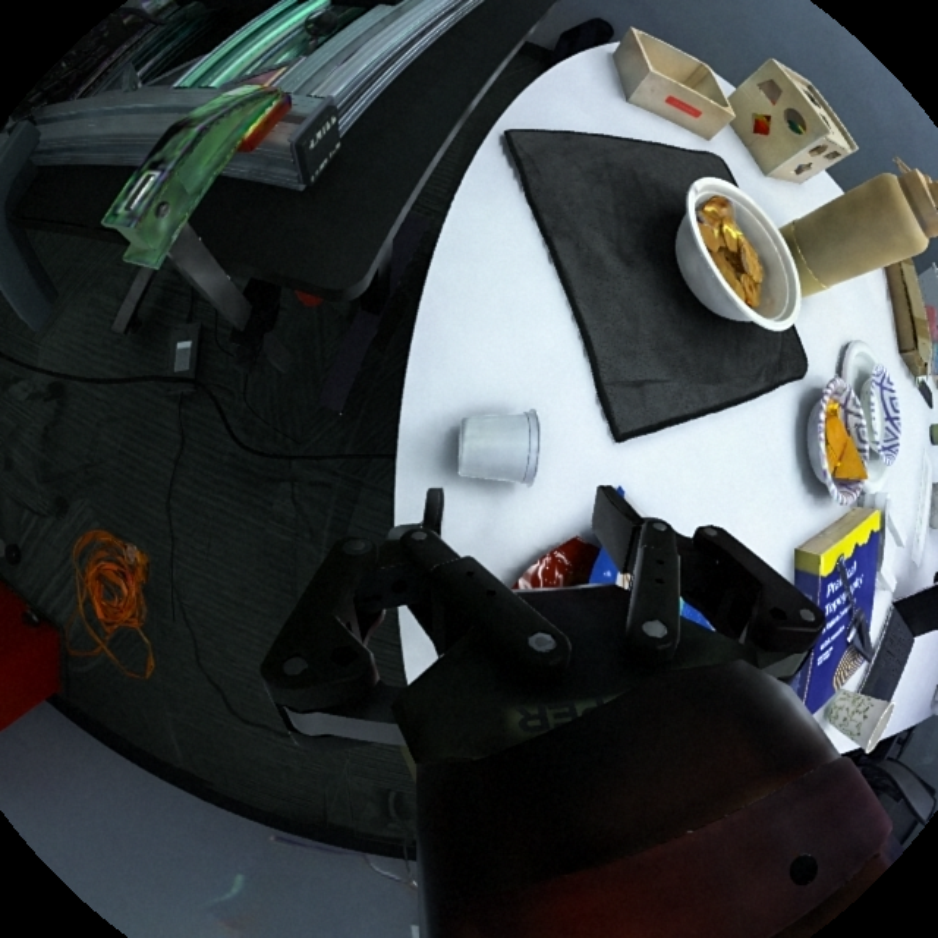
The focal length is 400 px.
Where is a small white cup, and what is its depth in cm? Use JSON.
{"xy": [488, 444], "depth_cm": 23.2}
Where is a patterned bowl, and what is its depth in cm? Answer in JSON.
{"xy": [884, 425], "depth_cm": 38.8}
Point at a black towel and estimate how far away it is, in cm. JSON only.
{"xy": [598, 179], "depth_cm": 29.2}
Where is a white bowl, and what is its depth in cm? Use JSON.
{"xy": [780, 261], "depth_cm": 27.6}
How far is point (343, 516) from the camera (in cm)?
96.3
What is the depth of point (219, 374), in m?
0.899
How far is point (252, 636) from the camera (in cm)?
90.9
